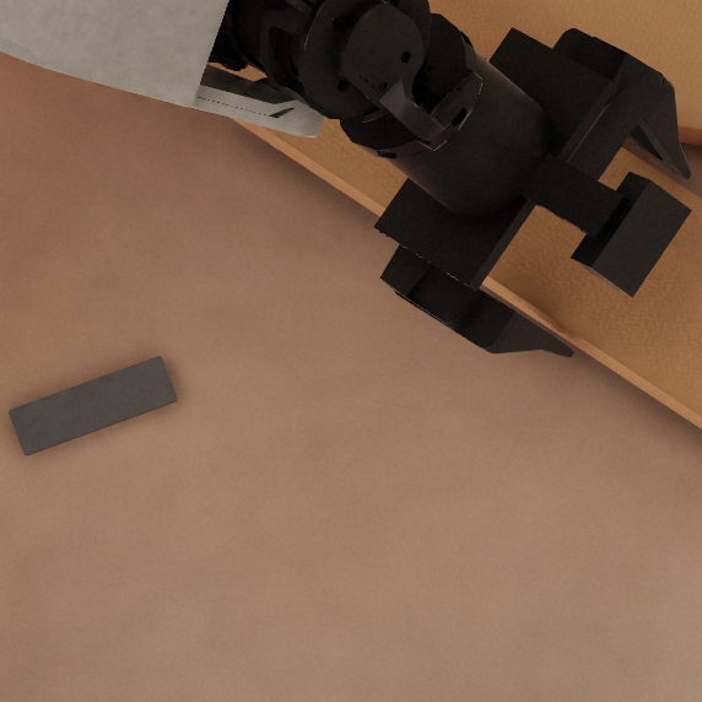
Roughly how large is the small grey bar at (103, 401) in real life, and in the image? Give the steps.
Actual size ≈ 7.0 cm
Edges: (16, 433), (170, 378)
Size in pixels = sqrt((170 - 16)^2 + (433 - 378)^2) = 164 px
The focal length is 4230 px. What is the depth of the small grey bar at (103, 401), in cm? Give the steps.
Depth = focal length * actual size / size in pixels = 4230 * 7.0 / 164 = 180.5 cm
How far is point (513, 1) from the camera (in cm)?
187.1
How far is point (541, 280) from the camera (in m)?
1.812
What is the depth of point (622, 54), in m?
1.757
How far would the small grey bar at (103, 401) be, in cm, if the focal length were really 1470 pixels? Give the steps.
Depth = focal length * actual size / size in pixels = 1470 * 7.0 / 164 = 62.7 cm
